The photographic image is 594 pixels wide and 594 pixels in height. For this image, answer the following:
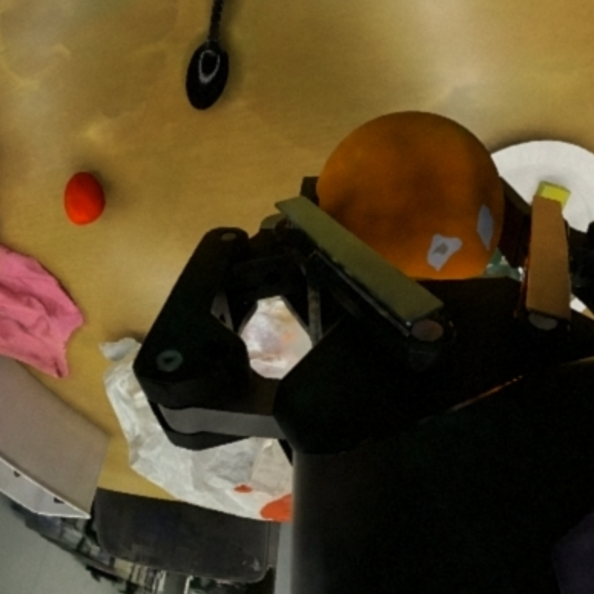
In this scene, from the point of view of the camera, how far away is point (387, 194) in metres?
0.117

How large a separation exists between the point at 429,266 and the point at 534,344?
0.201 feet

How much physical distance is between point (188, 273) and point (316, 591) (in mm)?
78

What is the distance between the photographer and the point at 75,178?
30.8 cm

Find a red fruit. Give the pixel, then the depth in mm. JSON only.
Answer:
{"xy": [79, 194], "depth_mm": 305}

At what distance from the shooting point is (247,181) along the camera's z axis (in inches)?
12.61

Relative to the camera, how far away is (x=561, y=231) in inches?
3.60

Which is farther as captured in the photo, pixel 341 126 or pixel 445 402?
pixel 341 126

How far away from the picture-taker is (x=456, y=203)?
11.7 cm

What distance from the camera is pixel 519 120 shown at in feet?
0.857

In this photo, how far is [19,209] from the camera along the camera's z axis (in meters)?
0.368

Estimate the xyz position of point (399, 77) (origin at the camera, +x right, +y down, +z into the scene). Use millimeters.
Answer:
(73, -155, 253)

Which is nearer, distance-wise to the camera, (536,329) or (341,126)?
(536,329)

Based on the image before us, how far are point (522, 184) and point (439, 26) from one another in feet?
0.494

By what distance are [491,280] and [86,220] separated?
12.75 inches

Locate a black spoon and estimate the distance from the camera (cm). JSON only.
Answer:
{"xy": [214, 63], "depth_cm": 25.8}

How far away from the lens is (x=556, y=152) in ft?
0.860

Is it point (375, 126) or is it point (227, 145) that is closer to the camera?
point (375, 126)

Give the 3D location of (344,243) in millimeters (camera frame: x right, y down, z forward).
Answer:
(11, -13, 94)
